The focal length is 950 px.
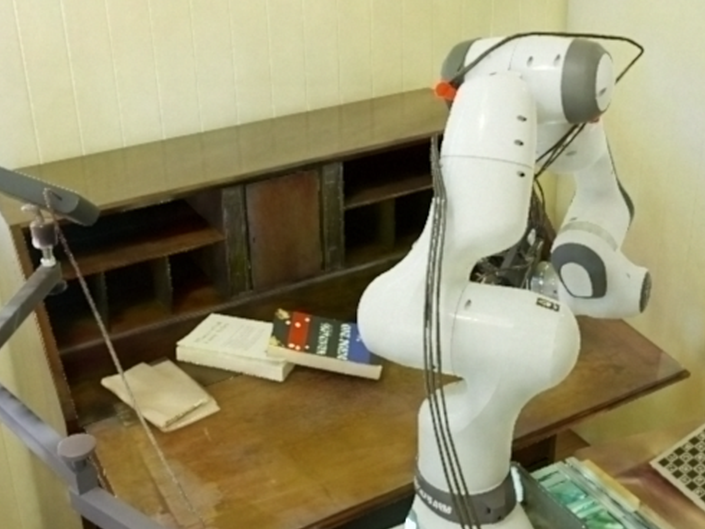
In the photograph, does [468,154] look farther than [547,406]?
No

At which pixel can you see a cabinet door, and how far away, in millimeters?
[279, 235], 1832 millimeters

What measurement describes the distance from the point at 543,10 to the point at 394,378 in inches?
44.99

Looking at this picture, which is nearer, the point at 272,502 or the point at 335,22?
the point at 272,502

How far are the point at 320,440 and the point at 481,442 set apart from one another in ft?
1.376

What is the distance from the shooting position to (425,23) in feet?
7.059

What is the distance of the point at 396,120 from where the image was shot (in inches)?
77.98

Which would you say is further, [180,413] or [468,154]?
[180,413]

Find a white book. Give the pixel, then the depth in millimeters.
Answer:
(252, 344), 1643 millimeters

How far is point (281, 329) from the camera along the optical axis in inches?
63.62

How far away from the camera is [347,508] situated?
54.22 inches

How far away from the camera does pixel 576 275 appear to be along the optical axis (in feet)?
4.785

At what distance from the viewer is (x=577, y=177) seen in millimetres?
1482

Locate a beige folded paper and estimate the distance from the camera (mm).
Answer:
(153, 380), 1588 mm

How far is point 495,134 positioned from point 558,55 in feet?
0.501

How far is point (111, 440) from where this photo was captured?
146.4cm

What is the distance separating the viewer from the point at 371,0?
81.04 inches

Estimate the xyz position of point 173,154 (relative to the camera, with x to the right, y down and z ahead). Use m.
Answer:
(-0.346, -0.213, 1.828)

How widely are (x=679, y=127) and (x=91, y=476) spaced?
166.0 centimetres

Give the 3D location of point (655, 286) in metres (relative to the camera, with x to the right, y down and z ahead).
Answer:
(0.734, 0.052, 2.332)
